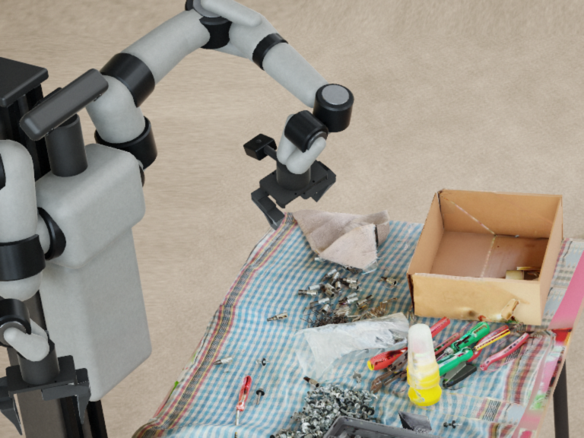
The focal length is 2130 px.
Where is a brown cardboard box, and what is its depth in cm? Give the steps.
Pixel: (493, 242)
Endpoints: (414, 250), (556, 260)
Span in the image = sqrt((556 - 414)^2 + (260 - 250)^2) = 142 px
Physical span: about 24.3 cm
Distance = focal length * physical span / span in the image = 2130 * 24.3 / 142 = 364.5 cm
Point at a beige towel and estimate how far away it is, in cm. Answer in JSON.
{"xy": [334, 237], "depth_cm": 379.7}
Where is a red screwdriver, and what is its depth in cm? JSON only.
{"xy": [248, 384], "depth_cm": 344.4}
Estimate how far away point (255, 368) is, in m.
3.51
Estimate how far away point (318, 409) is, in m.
3.36
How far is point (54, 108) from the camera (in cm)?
331.8
